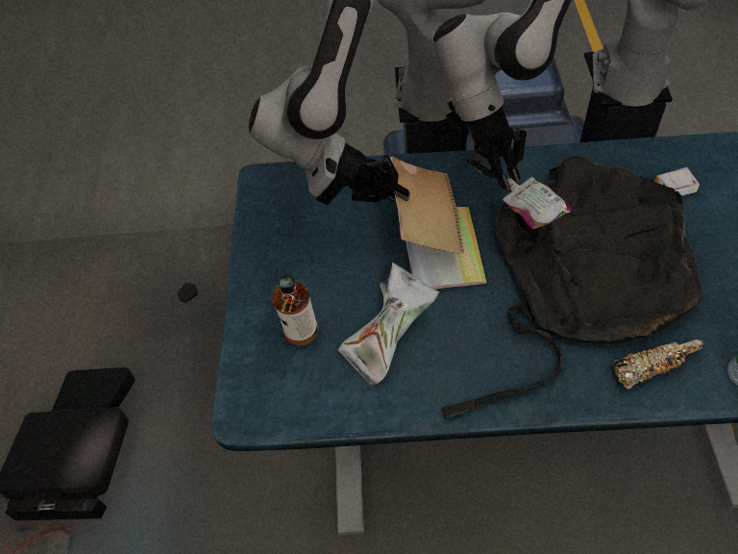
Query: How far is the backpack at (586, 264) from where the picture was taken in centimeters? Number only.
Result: 146
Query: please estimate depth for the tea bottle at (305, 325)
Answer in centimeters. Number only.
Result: 136
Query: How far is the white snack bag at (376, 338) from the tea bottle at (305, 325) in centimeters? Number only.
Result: 14
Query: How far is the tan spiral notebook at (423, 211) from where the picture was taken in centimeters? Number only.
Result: 146
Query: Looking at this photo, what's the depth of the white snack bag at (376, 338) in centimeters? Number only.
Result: 135
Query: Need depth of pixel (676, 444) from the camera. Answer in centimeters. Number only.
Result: 202
